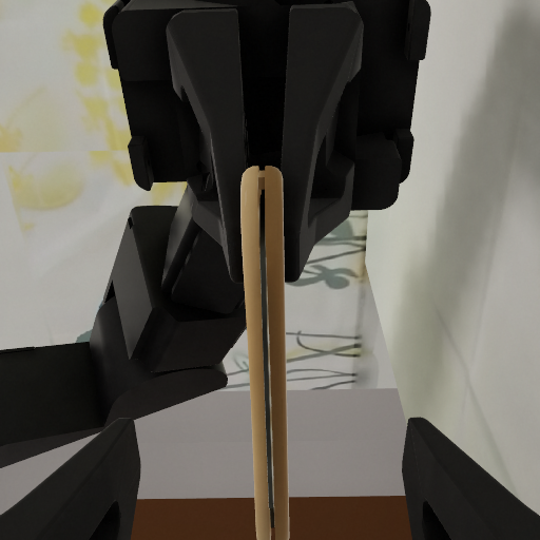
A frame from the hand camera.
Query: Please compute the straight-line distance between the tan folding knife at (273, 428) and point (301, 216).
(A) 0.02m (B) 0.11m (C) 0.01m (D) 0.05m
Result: D
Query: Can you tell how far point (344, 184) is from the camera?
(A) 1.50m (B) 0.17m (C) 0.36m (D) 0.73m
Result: B
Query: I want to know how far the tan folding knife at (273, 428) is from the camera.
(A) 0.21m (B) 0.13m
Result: B
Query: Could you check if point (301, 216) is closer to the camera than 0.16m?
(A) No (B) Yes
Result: B
